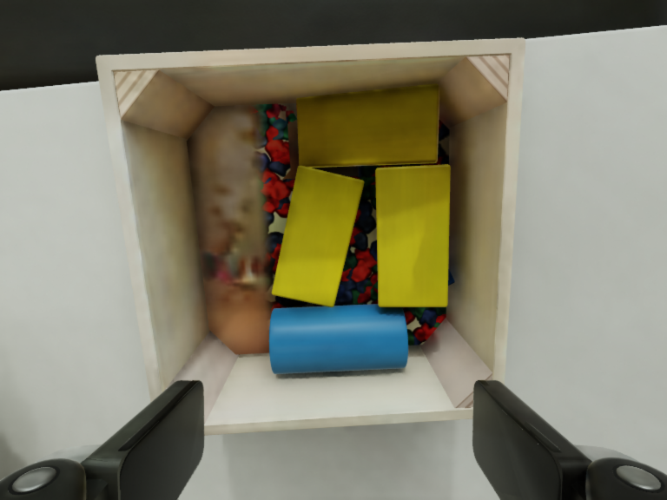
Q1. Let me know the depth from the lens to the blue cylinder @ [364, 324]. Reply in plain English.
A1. The camera is separated from the blue cylinder @ [364, 324] by 15.5 cm.

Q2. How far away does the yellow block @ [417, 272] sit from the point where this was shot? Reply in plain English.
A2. In this image, the depth of the yellow block @ [417, 272] is roughly 15.0 cm.

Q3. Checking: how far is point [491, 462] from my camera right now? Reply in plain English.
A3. The estimated depth of point [491, 462] from the camera is 8.5 cm.

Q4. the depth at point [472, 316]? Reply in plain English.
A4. In this image, the depth of point [472, 316] is roughly 14.9 cm.

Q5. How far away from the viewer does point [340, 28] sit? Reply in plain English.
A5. The camera depth at point [340, 28] is 40.1 cm.

